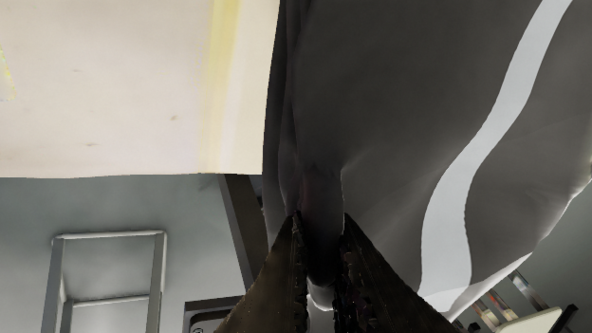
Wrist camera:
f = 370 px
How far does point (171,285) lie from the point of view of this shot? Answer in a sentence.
That's 1398 millimetres.
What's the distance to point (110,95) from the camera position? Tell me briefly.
About 251 millimetres from the camera.
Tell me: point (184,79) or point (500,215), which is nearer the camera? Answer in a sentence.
Point (500,215) is closer.
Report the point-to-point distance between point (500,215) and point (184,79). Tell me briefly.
Best guess: 210 millimetres.
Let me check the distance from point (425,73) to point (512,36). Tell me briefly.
About 32 millimetres apart.
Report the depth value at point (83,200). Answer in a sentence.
Its depth is about 1101 millimetres.
